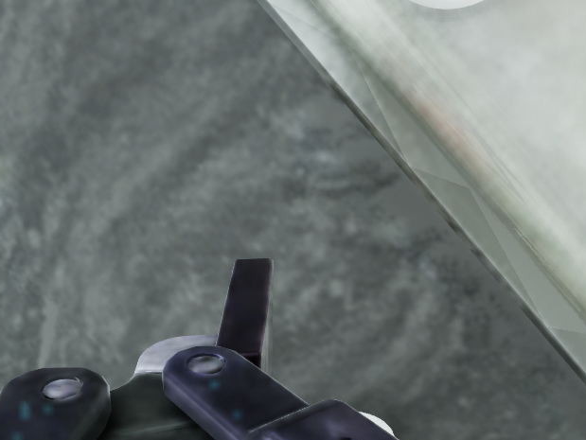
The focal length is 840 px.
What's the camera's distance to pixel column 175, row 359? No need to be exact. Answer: Approximately 12 centimeters.
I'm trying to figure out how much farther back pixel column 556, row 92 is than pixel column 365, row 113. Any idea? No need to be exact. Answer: That's about 12 centimeters.
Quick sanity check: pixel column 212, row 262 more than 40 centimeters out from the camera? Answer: no
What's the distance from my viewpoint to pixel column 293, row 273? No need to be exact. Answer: I'd estimate 27 centimeters.
